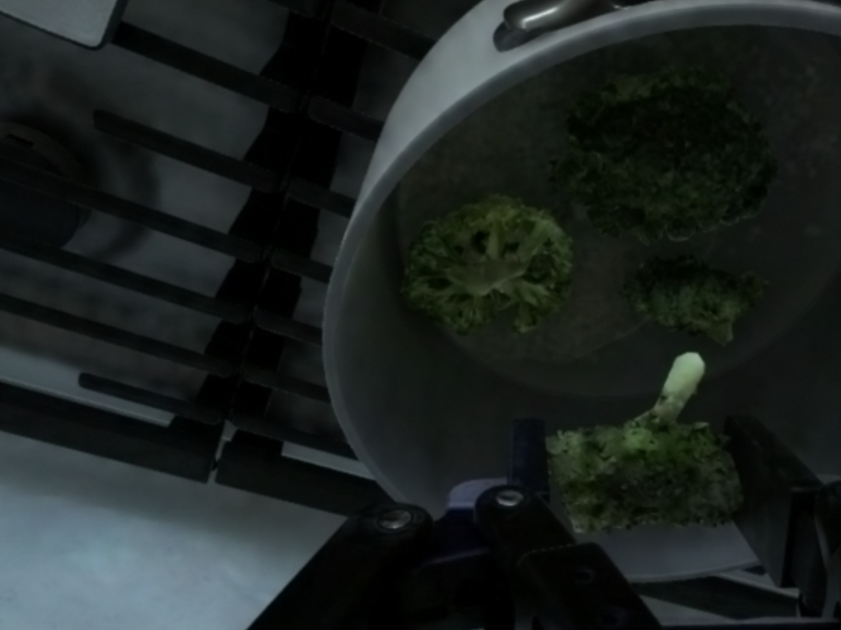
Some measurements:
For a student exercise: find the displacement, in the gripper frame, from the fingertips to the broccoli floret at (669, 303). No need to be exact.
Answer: right by 4 cm, then up by 1 cm, then forward by 12 cm
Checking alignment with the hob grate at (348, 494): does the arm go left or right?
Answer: left
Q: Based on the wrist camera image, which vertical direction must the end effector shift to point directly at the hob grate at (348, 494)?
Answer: down
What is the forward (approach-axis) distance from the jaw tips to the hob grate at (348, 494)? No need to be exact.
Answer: 21 cm
